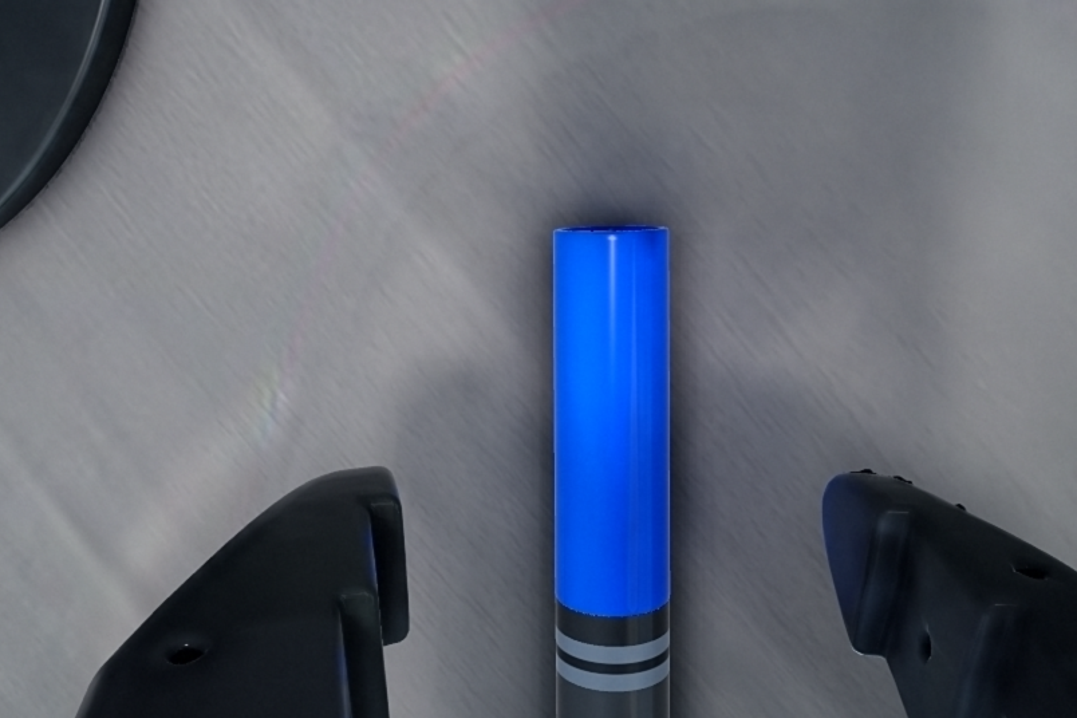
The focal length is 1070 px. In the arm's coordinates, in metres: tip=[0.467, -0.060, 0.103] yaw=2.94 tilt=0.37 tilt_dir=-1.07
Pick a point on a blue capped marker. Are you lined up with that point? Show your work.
Blue capped marker: at (634, 701)
Spot straight below the gripper: (659, 365)
Offset right in the image ≈ -0.001 m
Offset up in the image ≈ -0.041 m
Image right, in the arm's axes = (cos(yaw), sin(yaw)) = (cos(2.94), sin(2.94)) = (-0.980, 0.200)
Image up, in the arm's axes = (-sin(yaw), cos(yaw)) = (-0.200, -0.980)
Move = offset right · image right + offset up · image up = -0.001 · (-0.980, 0.200) + (-0.041) · (-0.200, -0.980) = (0.009, 0.040) m
New position = tip + move = (0.467, -0.060) + (0.009, 0.040) = (0.476, -0.020) m
Distance to move = √(0.009² + 0.040²) = 0.041 m
Lined up (within 0.02 m)? 0.041 ≥ 0.02, so no
